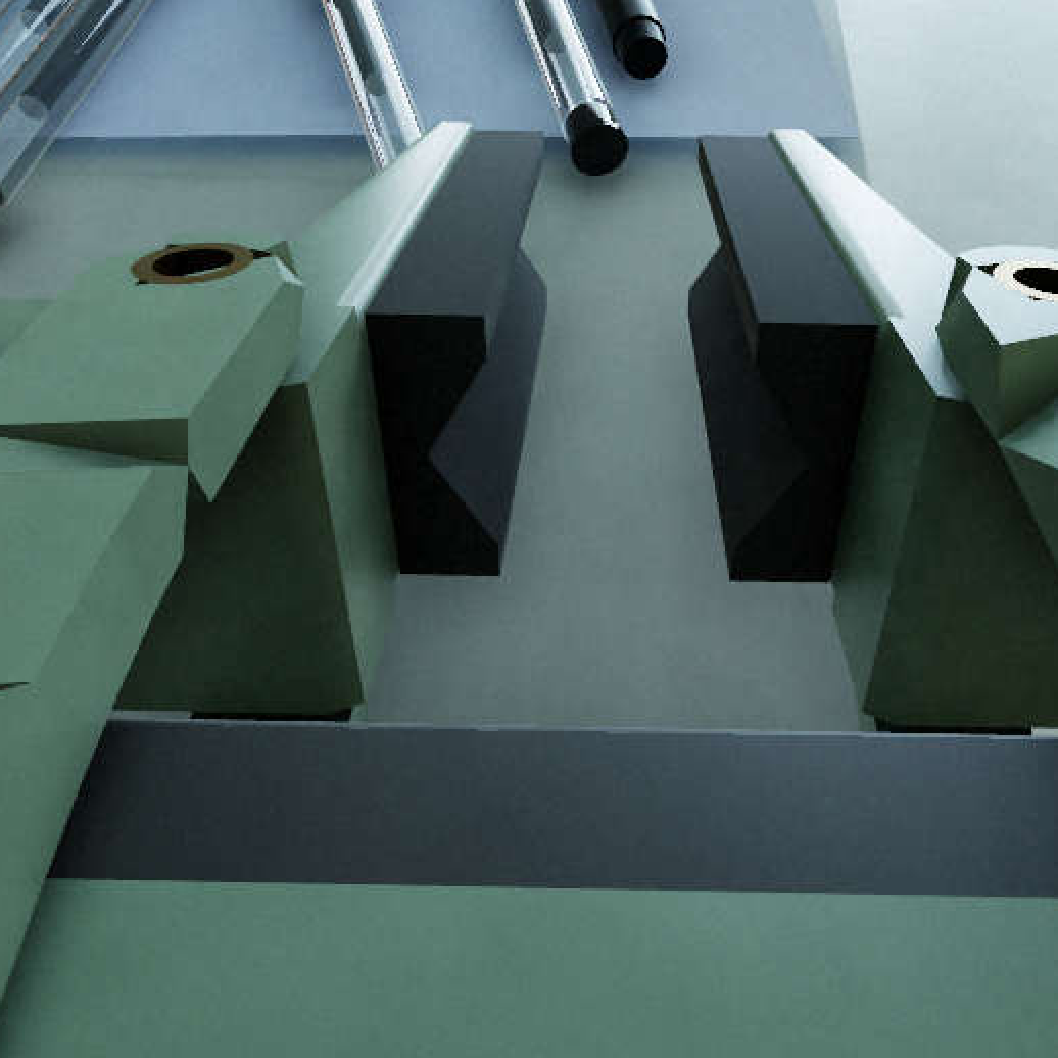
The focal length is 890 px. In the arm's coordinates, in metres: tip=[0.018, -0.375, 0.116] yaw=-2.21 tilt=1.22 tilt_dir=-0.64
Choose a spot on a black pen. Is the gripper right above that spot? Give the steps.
Black pen: pixel (619, 1)
Where the gripper would land: (614, 381)
Error right in the image ≈ 0.000 m
Error up in the image ≈ 0.086 m
Image right, in the arm's axes = (cos(yaw), sin(yaw)) = (cos(-2.21), sin(-2.21)) = (-0.597, -0.803)
Image up, in the arm's axes = (-sin(yaw), cos(yaw)) = (0.803, -0.597)
Move = error right · image right + error up · image up = 0.000 · (-0.597, -0.803) + 0.086 · (0.803, -0.597) = (0.069, -0.051) m
Target = tip + move = (0.018, -0.375) + (0.069, -0.051) = (0.087, -0.426) m
Distance to move = √(0.069² + (-0.051)²) = 0.086 m
Lined up (within 0.02 m)? 0.086 ≥ 0.02, so no
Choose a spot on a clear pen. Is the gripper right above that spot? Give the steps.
Clear pen: pixel (585, 86)
Where the gripper would land: (614, 381)
Error right in the image ≈ -0.006 m
Error up in the image ≈ 0.055 m
Image right, in the arm's axes = (cos(yaw), sin(yaw)) = (cos(-2.21), sin(-2.21)) = (-0.597, -0.803)
Image up, in the arm's axes = (-sin(yaw), cos(yaw)) = (0.803, -0.597)
Move = error right · image right + error up · image up = -0.006 · (-0.597, -0.803) + 0.055 · (0.803, -0.597) = (0.048, -0.028) m
Target = tip + move = (0.018, -0.375) + (0.048, -0.028) = (0.066, -0.403) m
Distance to move = √(0.048² + (-0.028)²) = 0.056 m
Lined up (within 0.02 m)? 0.056 ≥ 0.02, so no
